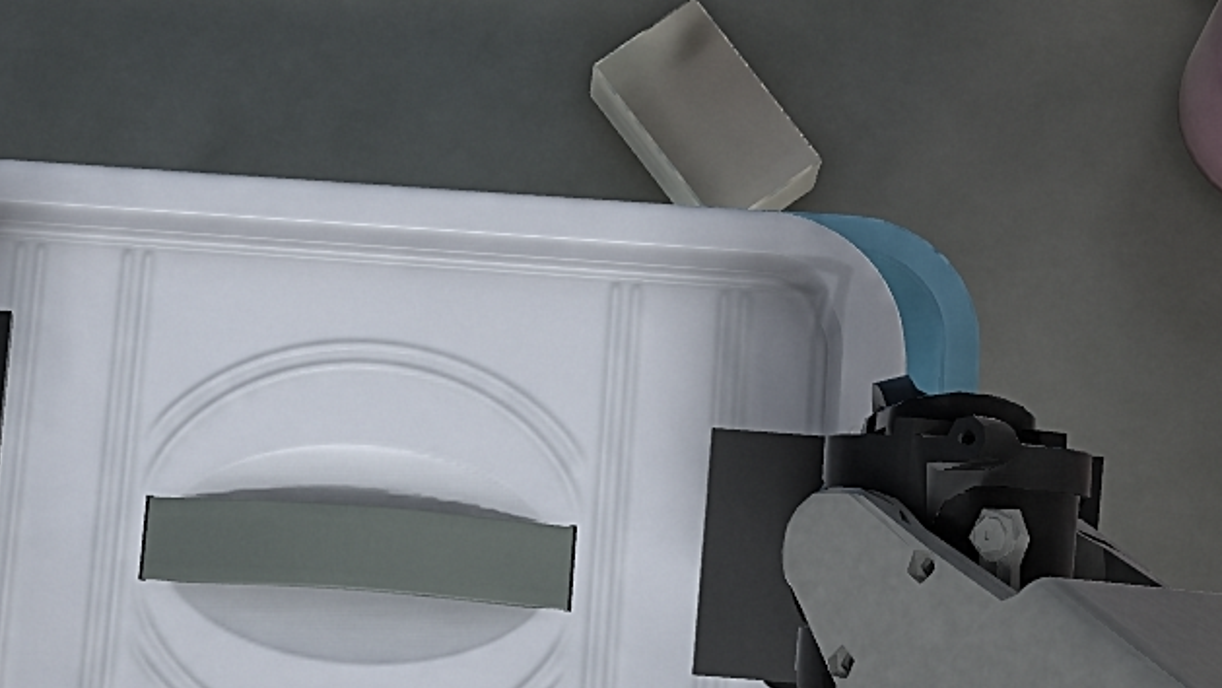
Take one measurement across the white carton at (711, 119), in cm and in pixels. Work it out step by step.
Real size ≈ 5.0 cm
Endpoints: (647, 170), (761, 81)
Apparent size = √((761 − 647)² + (170 − 81)²) = 145 px
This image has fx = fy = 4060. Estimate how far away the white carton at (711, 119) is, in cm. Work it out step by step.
Distance = focal length × real size / apparent size = 4060 × 5.0 / 145 = 140.0 cm
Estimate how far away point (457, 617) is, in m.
1.172
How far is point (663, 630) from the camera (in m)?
1.166
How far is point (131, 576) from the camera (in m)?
1.175
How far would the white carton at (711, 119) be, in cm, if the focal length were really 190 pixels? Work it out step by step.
Distance = focal length × real size / apparent size = 190 × 5.0 / 145 = 6.6 cm
